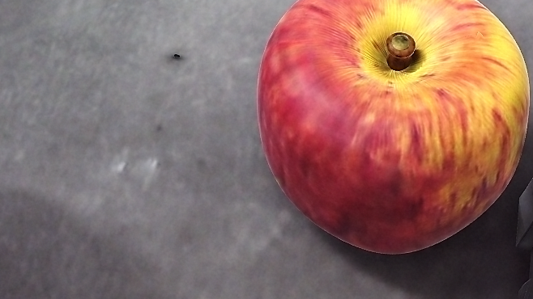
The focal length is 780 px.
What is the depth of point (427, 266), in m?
0.223
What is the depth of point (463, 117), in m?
0.175
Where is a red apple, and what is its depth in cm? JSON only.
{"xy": [370, 112], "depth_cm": 17.8}
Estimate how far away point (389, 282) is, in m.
0.222
